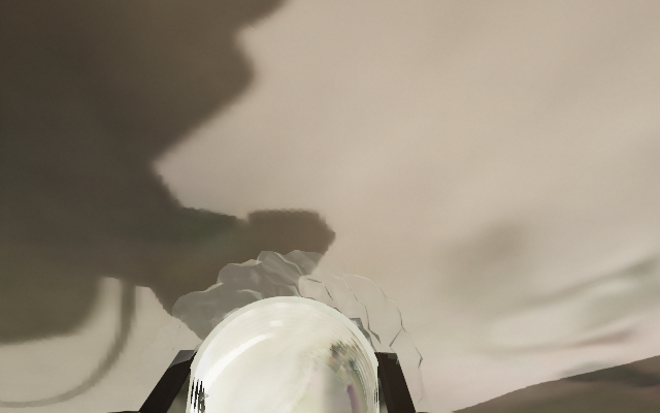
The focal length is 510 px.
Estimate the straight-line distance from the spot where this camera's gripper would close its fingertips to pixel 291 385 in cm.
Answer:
4.2

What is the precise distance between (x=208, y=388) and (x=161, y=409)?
4.3 centimetres

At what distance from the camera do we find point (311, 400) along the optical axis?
193mm

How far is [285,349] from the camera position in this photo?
196 mm

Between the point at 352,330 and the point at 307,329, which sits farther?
the point at 307,329

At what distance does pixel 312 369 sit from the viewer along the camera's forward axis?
19.8 centimetres

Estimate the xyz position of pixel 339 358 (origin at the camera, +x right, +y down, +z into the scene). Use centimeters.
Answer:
(0.4, 5.5, 18.3)

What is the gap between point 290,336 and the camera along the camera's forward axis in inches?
7.24

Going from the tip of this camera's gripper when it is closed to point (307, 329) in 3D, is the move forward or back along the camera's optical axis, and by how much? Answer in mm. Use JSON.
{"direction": "forward", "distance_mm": 19}

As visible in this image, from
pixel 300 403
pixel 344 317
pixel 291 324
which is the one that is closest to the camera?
pixel 344 317

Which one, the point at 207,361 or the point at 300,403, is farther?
the point at 300,403

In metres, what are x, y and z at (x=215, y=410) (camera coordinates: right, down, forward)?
(-0.039, 0.069, 0.172)

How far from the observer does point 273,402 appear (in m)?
0.192

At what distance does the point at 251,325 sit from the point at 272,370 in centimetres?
4.5

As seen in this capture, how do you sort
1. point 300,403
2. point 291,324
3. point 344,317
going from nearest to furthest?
point 344,317, point 291,324, point 300,403

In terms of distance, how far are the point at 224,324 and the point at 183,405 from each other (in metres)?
0.024

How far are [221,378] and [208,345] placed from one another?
1.29 inches

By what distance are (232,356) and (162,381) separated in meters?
0.043

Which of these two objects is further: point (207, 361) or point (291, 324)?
point (291, 324)

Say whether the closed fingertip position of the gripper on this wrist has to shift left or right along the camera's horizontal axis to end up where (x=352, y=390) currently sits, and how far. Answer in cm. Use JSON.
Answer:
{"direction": "right", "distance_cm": 2.1}

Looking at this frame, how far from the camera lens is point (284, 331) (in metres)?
0.179

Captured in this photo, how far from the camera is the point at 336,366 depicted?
192 millimetres

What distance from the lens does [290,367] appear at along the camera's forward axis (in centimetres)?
19.8

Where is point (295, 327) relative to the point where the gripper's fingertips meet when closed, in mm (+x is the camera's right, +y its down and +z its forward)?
(1, -11, 19)

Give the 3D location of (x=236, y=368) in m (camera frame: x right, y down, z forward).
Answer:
(-0.034, 0.058, 0.184)

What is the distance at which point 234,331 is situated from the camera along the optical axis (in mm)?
157
